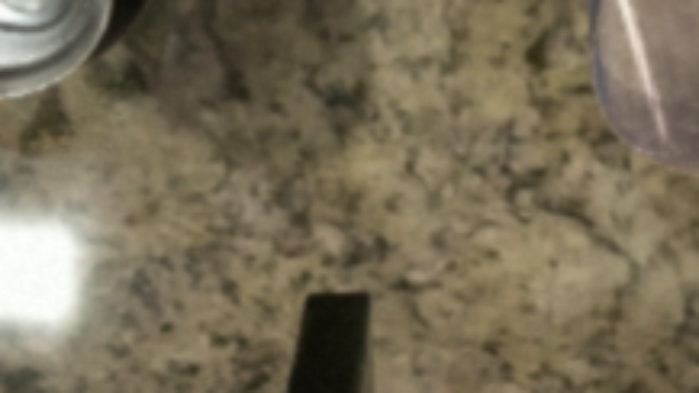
Query: From the camera's point of view, is the spot at pixel x=239, y=107 more than 70 centimetres away? Return a boolean.
Result: False
Query: Does the spot at pixel x=375, y=17 appear deeper in the image than the spot at pixel x=526, y=346? Return a boolean.
Result: False
Query: Straight-line distance, the spot at pixel x=526, y=346 to the spot at pixel x=239, y=107, in centimeters? Roughly is fine. Write numbers in words.
Result: Thirteen centimetres.
Query: Estimate how far the spot at pixel x=536, y=343 lies from the spot at pixel x=223, y=127 in the physical scene. Measure in centimeters. Roughly is fine. Write numbers in words.
Result: Thirteen centimetres.
Query: Along the viewing direction, how far away is the spot at pixel x=536, y=343, in centimeters? Roughly is fine. Write numbers in words.
Result: Forty-six centimetres.
